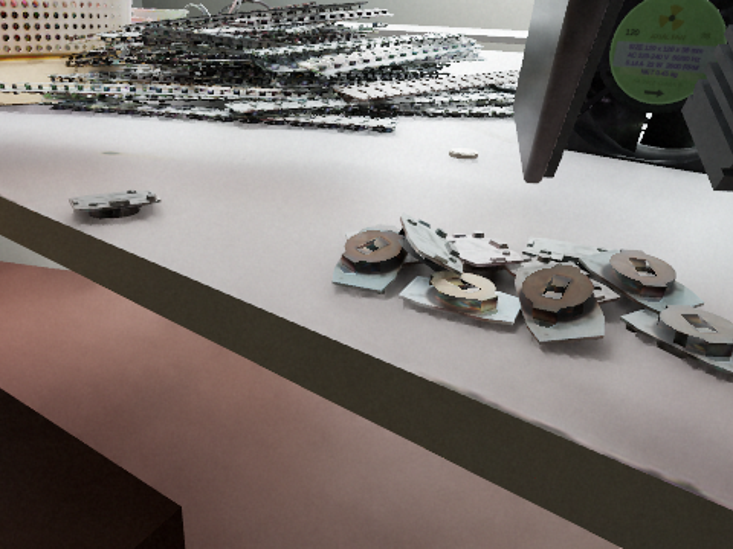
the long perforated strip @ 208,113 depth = 40.7 cm
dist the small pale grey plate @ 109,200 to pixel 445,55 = 44.2 cm
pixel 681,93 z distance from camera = 32.1 cm
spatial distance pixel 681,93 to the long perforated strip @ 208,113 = 28.1 cm
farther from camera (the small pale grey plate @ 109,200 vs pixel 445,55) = pixel 445,55
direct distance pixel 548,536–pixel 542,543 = 2.3 cm
